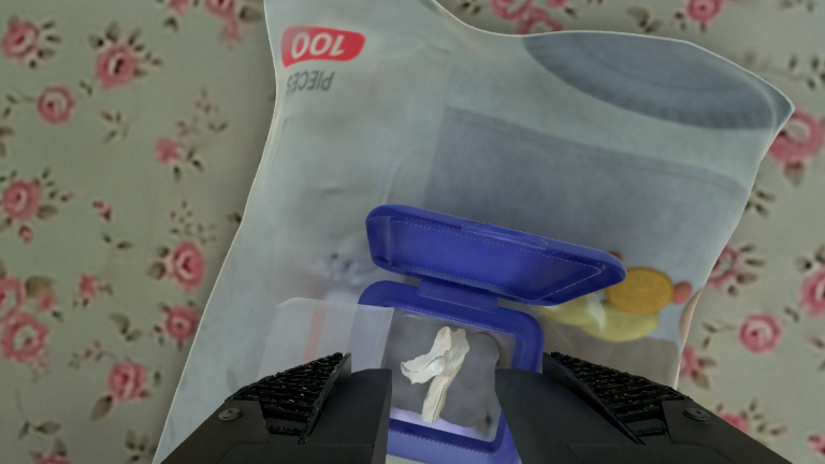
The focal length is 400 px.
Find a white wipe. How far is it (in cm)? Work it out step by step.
Pixel: (437, 359)
Edge pixels: (410, 360), (453, 379)
Size in the image = sqrt((453 - 410)**2 + (379 - 360)**2) = 47 px
Actual size ~ 1.8 cm
Distance = focal length * actual size / size in the image = 400 * 1.8 / 47 = 15.3 cm
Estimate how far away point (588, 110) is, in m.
0.135
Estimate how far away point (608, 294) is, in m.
0.137
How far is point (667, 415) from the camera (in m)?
0.087
